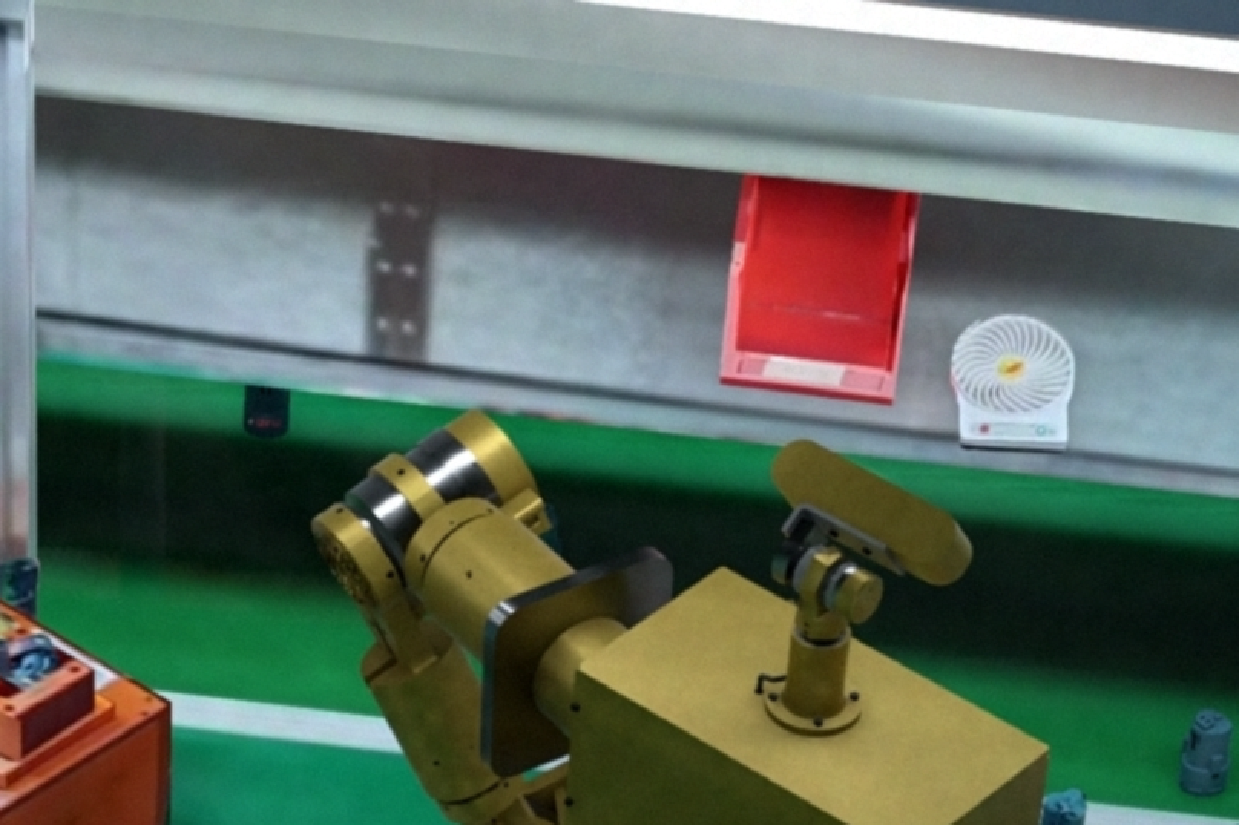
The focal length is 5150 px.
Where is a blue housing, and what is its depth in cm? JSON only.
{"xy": [1210, 779], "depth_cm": 458.2}
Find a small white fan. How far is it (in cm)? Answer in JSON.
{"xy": [1031, 396], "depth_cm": 433.2}
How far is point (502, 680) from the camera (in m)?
3.880
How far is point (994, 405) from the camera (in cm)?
433.0
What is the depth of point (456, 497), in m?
4.036
